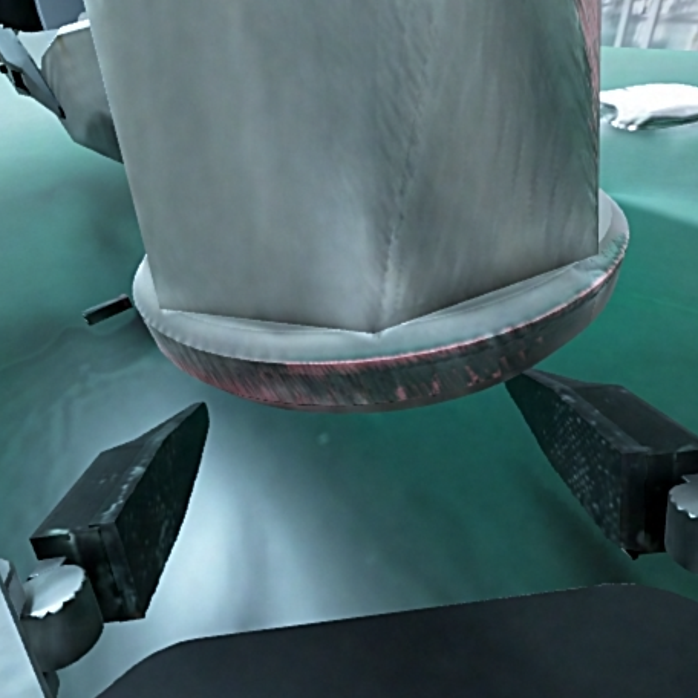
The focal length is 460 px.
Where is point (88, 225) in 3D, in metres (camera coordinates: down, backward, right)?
(-0.097, -0.347, -0.202)

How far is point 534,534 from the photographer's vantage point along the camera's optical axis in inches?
5.49

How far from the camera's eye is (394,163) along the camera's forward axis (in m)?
0.085

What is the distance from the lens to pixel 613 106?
0.434 metres

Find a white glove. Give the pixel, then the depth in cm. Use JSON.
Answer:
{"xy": [691, 106], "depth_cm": 41.3}

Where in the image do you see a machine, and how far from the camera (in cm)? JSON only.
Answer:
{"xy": [360, 51], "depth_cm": 7.7}

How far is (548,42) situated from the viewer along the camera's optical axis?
8.6 centimetres

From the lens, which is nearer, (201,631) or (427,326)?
(427,326)

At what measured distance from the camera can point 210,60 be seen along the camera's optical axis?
0.082 meters

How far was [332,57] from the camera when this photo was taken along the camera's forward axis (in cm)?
7.7

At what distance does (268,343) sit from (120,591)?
53 mm

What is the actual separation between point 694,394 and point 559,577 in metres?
0.096

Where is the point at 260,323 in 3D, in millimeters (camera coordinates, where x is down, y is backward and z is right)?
(-6, -109, -21)

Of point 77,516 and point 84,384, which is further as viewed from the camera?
point 84,384

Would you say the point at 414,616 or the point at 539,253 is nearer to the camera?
the point at 414,616

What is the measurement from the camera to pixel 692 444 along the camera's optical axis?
3.11 inches

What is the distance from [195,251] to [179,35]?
0.044m

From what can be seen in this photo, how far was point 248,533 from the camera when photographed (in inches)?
5.74

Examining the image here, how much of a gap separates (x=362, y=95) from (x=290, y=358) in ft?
0.180
